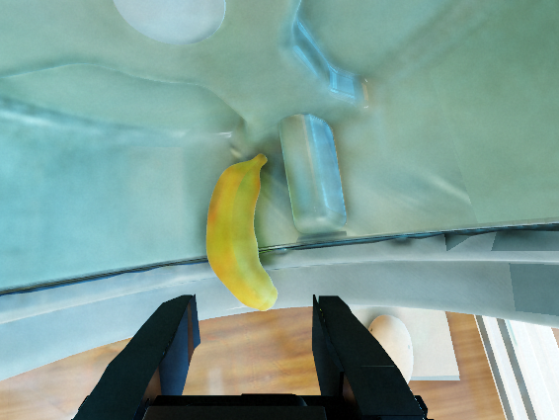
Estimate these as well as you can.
Lateral shift needed to align the end effector with the yellow banana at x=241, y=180?
Answer:
left by 0.9cm
Give the end-effector-frame move to the point at x=331, y=169, all three parts.
(A) right by 4.3cm, up by 5.9cm, forward by 4.5cm
(B) left by 4.3cm, down by 5.9cm, forward by 4.5cm
(C) right by 4.3cm, down by 5.9cm, forward by 4.5cm
(D) left by 4.3cm, up by 5.9cm, forward by 4.5cm
Answer:
A
how much do i slide the jaws over and up or down so they're lined up on the point at x=56, y=216
(A) left by 10.2cm, up by 3.8cm
(B) left by 10.2cm, down by 3.8cm
(C) right by 10.2cm, down by 3.8cm
(D) right by 10.2cm, up by 3.8cm
Answer:
A
Could you work out how far sideways the hand must move to line up with the point at x=131, y=294?
(A) right by 7.7cm
(B) left by 7.7cm
Answer:
B
Along the approach direction, how far must the gripper still advance to reach the yellow banana?
(A) 4.4cm
(B) 2.3cm
Answer:
A
how much further forward from the jaw tips to the point at x=131, y=294
(A) 9.4cm
(B) 14.6cm
(C) 6.0cm
(D) 3.9cm
Answer:
D
What is the forward (approach-axis) distance from the jaw tips to the point at x=56, y=216?
(A) 2.5cm
(B) 4.9cm
Answer:
A
